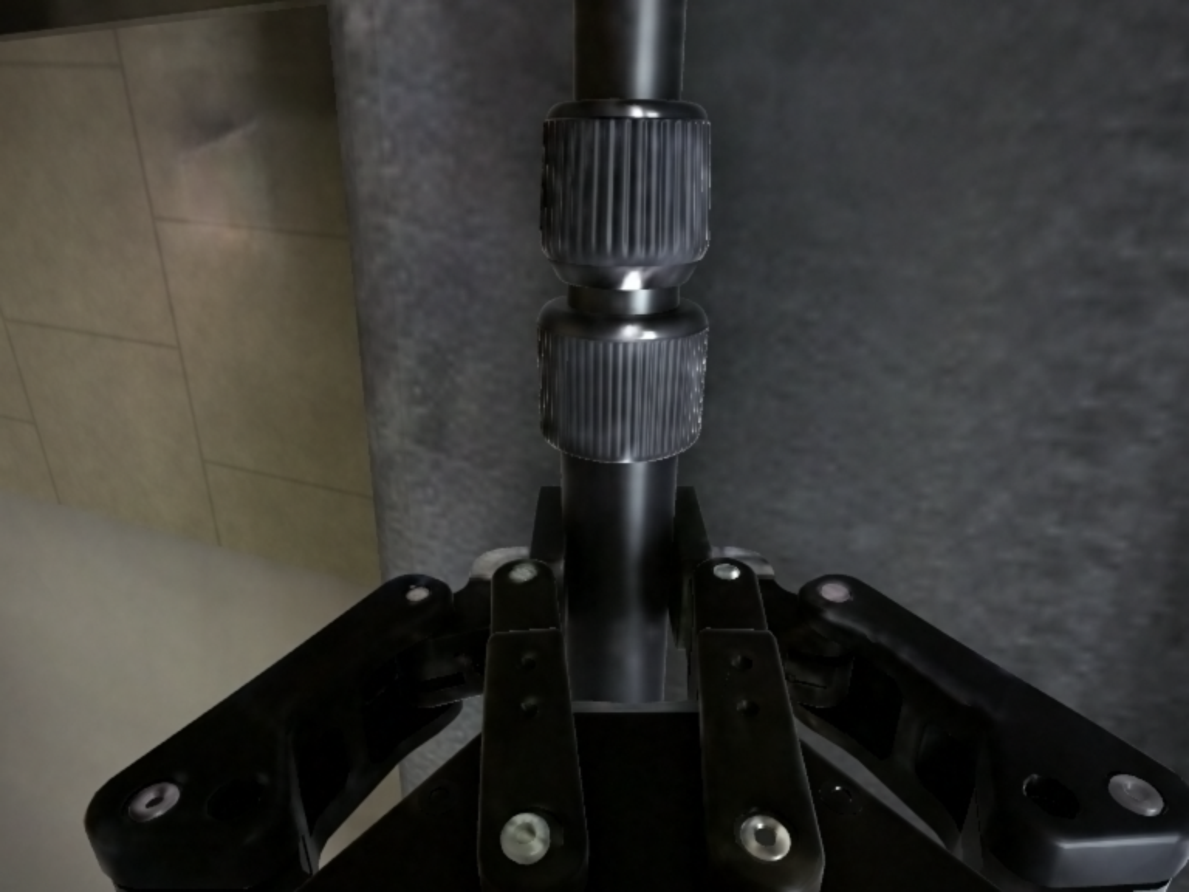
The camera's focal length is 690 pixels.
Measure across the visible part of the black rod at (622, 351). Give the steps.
Real size ≈ 3.1 cm
Edge pixels: (537, 350), (705, 352)
Size in the image = √((705 - 537)² + (352 - 350)²) = 168 px
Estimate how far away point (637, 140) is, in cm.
10.8
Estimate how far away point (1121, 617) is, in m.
0.166
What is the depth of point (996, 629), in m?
0.176
